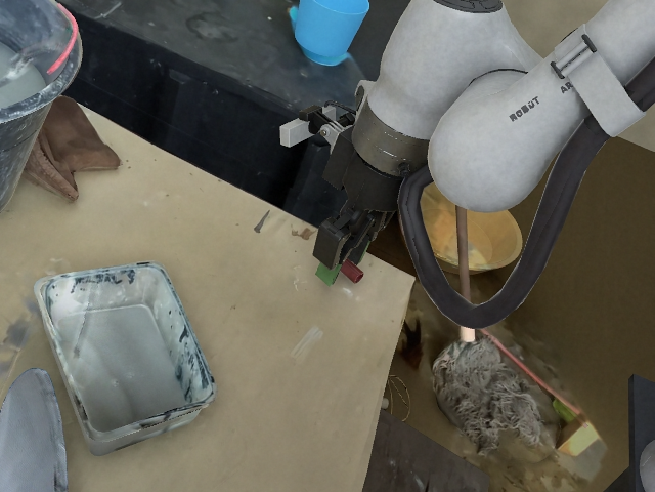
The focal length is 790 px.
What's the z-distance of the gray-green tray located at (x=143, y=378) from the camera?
~76.0cm
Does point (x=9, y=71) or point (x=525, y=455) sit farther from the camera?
point (x=525, y=455)
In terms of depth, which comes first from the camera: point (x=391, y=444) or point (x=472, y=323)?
point (x=472, y=323)
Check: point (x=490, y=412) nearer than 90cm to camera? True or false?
false
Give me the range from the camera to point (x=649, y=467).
~84.8cm
